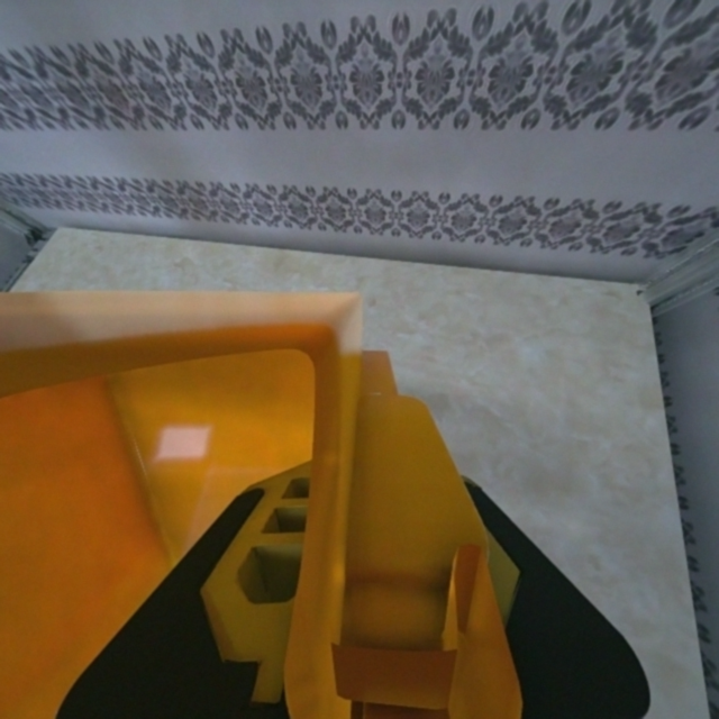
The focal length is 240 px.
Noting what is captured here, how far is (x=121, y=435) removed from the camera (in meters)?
0.10

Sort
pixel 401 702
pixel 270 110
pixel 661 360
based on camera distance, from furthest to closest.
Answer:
pixel 661 360 > pixel 270 110 > pixel 401 702

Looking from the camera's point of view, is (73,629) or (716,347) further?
(716,347)

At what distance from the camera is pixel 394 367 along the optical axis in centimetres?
33.6

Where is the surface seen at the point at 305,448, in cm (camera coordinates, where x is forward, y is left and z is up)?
(9.8, 2.2, -3.6)

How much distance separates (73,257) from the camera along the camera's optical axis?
0.49 meters

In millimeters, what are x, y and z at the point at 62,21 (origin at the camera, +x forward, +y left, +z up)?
(227, 281, 319)

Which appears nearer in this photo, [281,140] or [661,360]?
[281,140]

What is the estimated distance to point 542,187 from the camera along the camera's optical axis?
263 millimetres

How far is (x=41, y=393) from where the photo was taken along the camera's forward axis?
0.07 m

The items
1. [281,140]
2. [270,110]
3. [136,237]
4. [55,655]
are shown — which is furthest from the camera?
[136,237]

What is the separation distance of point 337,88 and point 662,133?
287mm

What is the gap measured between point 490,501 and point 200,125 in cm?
44.3

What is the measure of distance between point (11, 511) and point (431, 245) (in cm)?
42.8

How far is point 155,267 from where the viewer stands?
456 mm

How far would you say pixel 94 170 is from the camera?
38.2 cm

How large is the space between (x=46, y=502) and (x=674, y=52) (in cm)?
42.3

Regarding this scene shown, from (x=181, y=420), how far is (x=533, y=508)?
342 millimetres

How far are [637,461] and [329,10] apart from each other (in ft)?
1.69

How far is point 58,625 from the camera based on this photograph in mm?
81

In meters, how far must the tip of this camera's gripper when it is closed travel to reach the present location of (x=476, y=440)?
0.26

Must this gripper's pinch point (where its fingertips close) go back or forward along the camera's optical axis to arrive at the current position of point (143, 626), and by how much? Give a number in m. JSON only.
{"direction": "back", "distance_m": 0.063}

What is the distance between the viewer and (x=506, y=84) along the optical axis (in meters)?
0.20

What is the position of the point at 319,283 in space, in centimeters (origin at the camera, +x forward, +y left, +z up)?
(39.8, 6.6, 12.6)

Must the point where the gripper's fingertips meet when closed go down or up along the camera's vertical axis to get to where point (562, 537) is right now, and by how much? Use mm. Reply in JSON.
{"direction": "down", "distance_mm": 151}

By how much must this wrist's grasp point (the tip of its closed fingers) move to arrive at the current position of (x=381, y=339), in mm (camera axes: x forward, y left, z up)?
(260, -32, 66)
